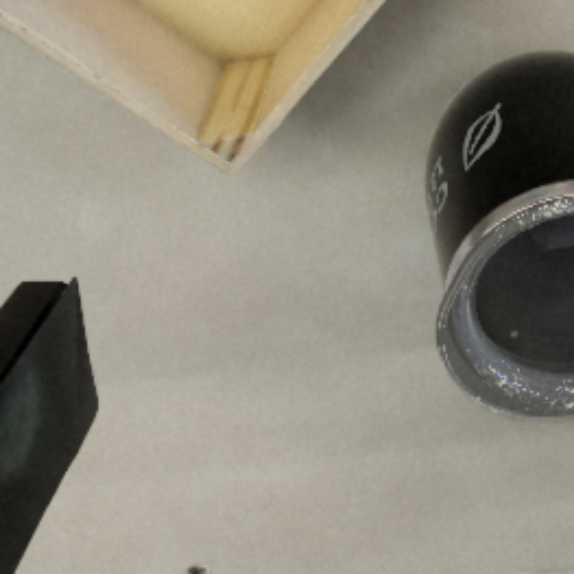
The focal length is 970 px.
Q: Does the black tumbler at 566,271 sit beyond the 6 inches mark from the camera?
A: yes
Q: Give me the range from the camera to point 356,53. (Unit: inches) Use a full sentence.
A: From where the picture was taken, point 356,53 is about 14.0 inches away.
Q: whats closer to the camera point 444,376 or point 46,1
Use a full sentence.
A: Of point 444,376 and point 46,1, the one in front from the camera's view is point 46,1.
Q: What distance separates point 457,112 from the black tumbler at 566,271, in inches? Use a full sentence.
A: The direct distance between point 457,112 and the black tumbler at 566,271 works out to 2.8 inches.
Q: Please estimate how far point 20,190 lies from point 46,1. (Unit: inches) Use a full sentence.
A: The distance from point 20,190 to point 46,1 is 4.5 inches.
